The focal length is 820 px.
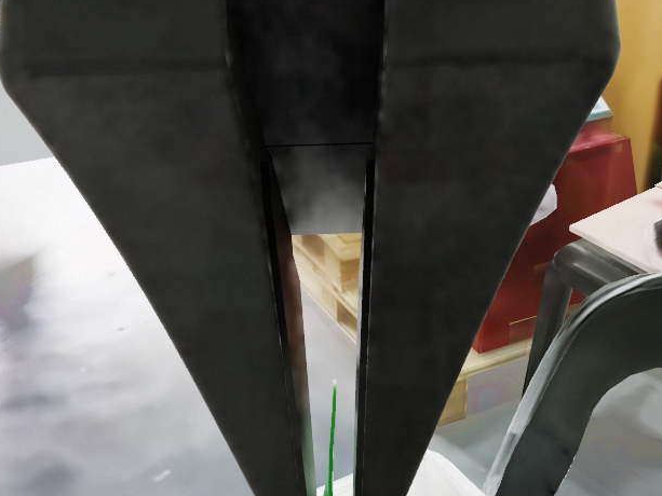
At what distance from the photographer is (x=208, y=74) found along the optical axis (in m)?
0.071

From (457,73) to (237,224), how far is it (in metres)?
0.032

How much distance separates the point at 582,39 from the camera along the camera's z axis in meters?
0.069

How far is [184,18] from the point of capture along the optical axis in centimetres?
7.0

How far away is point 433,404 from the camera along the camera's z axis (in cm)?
11.2

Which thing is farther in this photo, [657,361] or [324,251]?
[324,251]

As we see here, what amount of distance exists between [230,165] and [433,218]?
24 millimetres

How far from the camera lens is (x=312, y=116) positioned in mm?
110

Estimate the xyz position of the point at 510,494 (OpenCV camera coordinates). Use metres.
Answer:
(0.174, 0.240, 0.796)

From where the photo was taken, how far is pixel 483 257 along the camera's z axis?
0.316ft

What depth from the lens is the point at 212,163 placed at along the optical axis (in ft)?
0.273

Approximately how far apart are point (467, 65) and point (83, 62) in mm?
33

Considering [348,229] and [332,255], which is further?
[332,255]

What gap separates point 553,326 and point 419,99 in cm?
157.7

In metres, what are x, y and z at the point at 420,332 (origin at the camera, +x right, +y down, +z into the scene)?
(0.011, 0.011, 0.105)

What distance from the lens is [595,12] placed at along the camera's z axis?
7.0cm

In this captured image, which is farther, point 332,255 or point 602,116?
point 332,255
